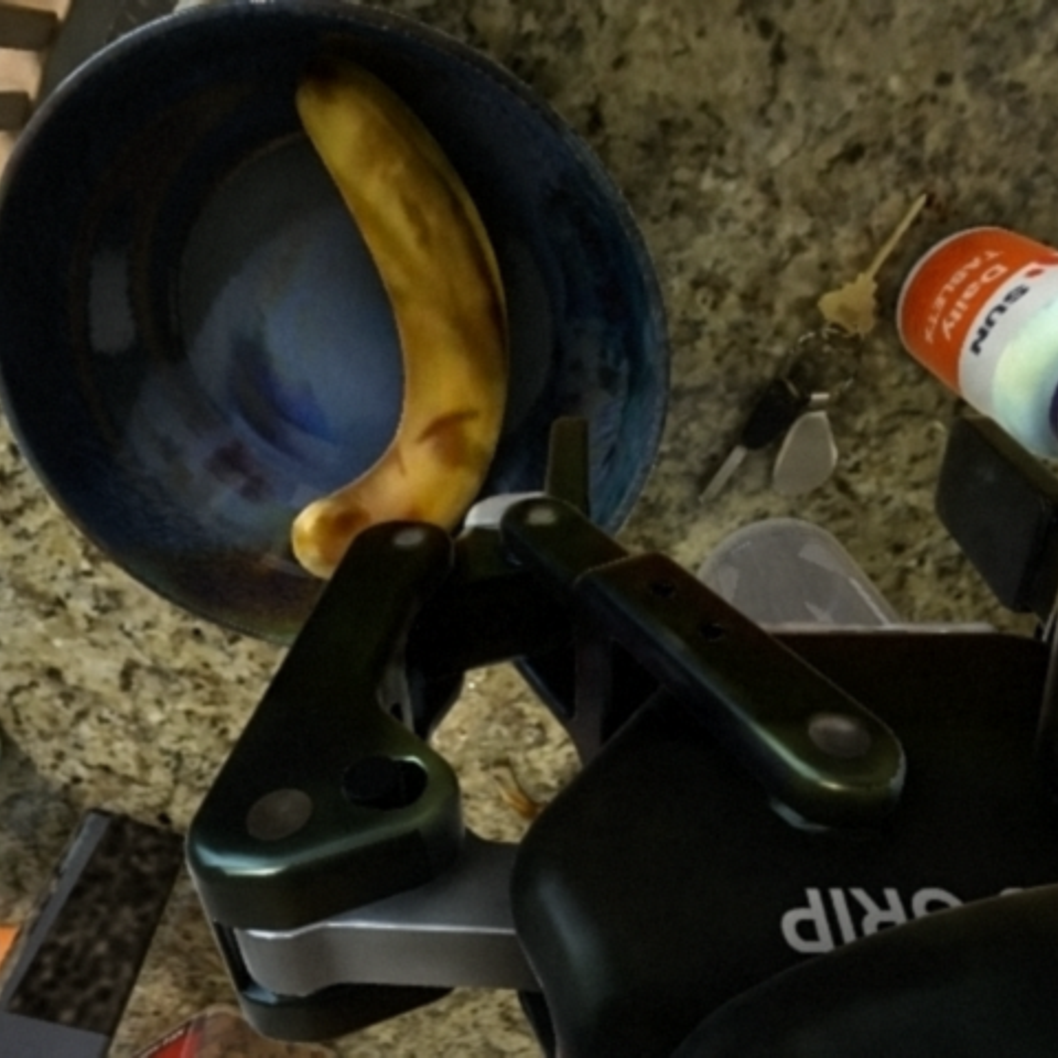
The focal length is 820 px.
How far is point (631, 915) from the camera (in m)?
0.066
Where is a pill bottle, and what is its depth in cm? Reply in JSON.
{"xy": [955, 309], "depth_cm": 25.5}
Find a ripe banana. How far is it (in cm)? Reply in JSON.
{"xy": [448, 311], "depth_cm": 24.2}
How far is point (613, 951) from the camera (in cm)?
6.4
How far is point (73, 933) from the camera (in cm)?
35.2
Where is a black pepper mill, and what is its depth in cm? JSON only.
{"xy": [84, 990], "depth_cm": 33.8}
